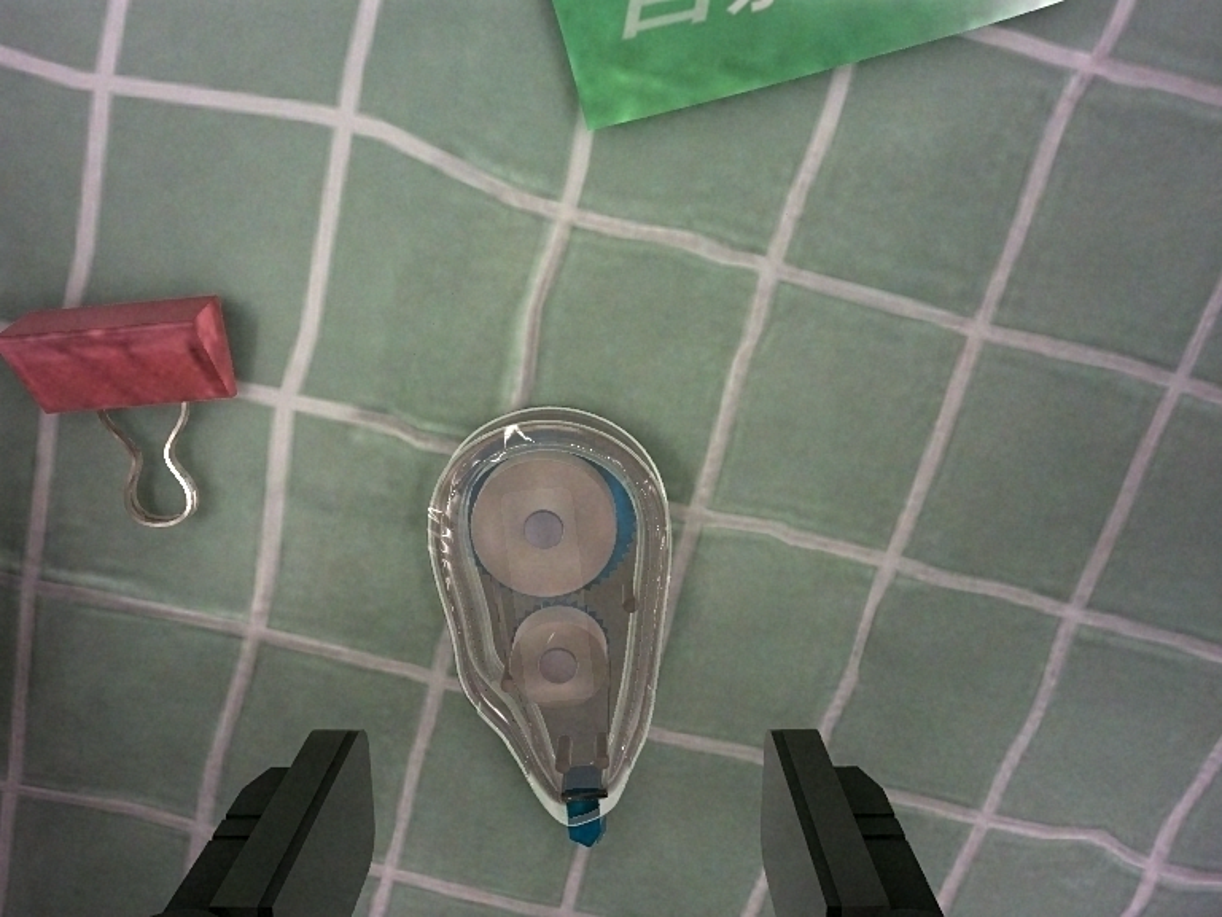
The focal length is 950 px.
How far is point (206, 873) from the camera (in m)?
0.108
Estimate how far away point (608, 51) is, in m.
0.155
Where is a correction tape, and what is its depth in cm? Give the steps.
Pixel: (514, 597)
Endpoints: (549, 406), (549, 813)
Size in the image = 813 − 406 = 407 px
Physical size ≈ 7.8 cm
Depth = focal length × physical size ÷ size in the image = 950 × 7.8 ÷ 407 = 18.2 cm
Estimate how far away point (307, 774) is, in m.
0.120
